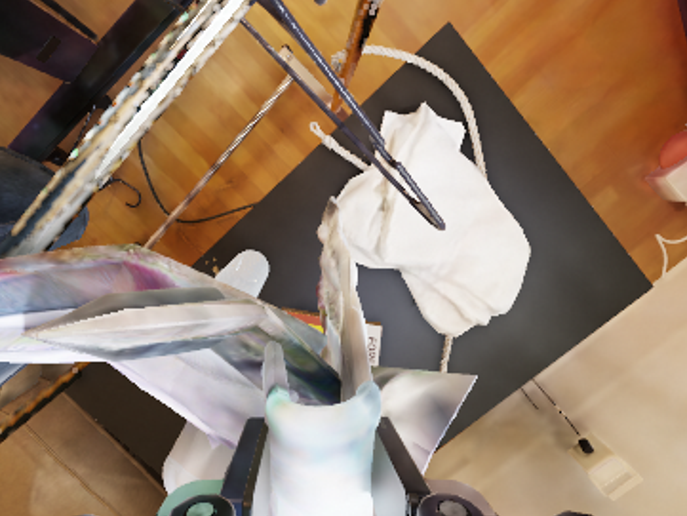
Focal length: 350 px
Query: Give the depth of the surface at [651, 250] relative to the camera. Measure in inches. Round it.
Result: 45 inches
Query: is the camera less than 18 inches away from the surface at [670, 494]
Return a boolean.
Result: false
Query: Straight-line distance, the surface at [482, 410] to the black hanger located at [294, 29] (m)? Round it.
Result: 0.68 metres
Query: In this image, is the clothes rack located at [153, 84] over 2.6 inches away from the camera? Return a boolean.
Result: true
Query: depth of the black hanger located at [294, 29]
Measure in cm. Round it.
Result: 23 centimetres
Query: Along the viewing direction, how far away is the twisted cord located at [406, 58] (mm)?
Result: 532 millimetres
